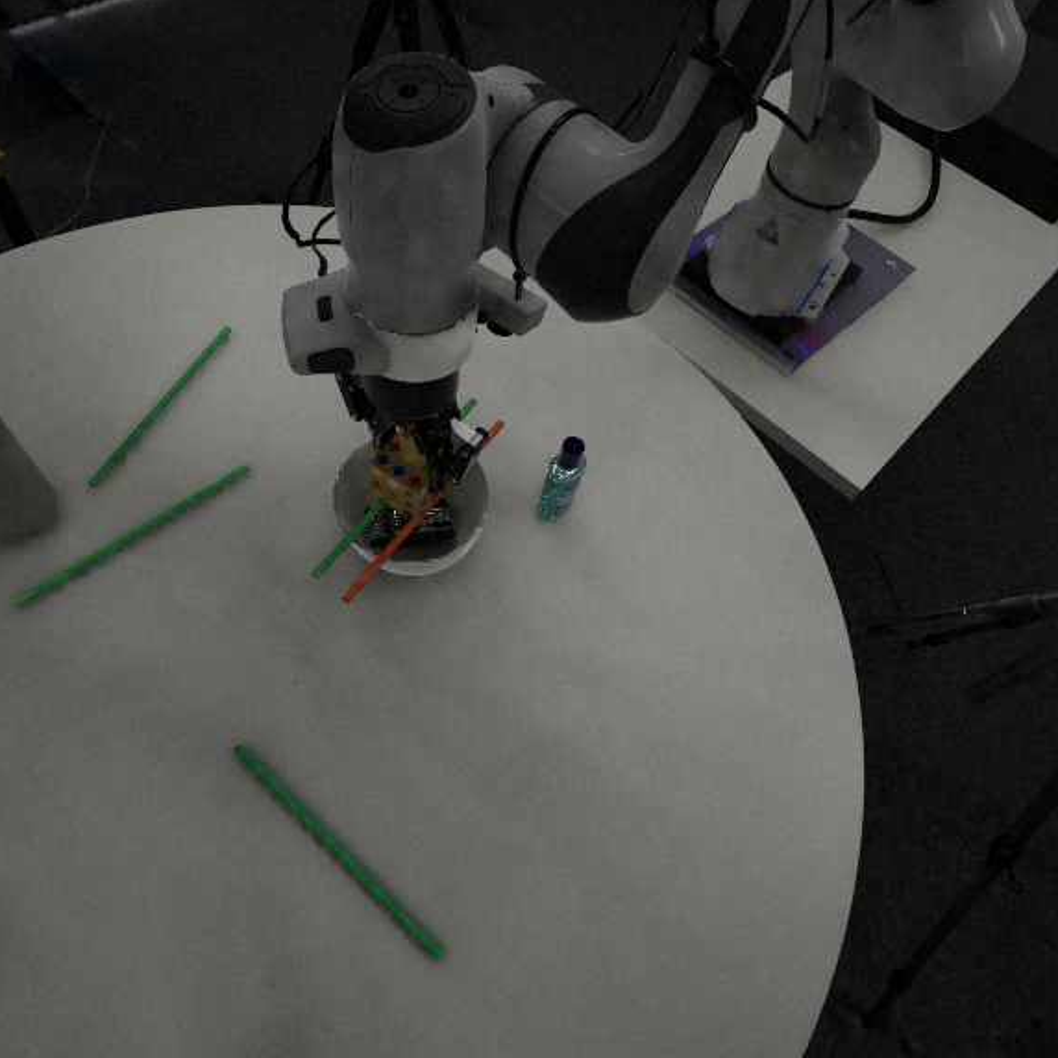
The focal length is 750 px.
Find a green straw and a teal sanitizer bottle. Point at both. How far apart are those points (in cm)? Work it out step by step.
Green straw: pixel (326, 835), depth ≈ 63.3 cm
Teal sanitizer bottle: pixel (559, 481), depth ≈ 75.1 cm
Gap in the image plane ≈ 36.9 cm
Depth gap = 75.1 - 63.3 = 11.8 cm
Straight-line distance = √(gap in the image plane² + depth gap²) = √(36.9² + 11.8²) = 38.7 cm
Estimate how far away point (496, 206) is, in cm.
44.9
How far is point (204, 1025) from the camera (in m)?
0.56
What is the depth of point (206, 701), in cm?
68.2
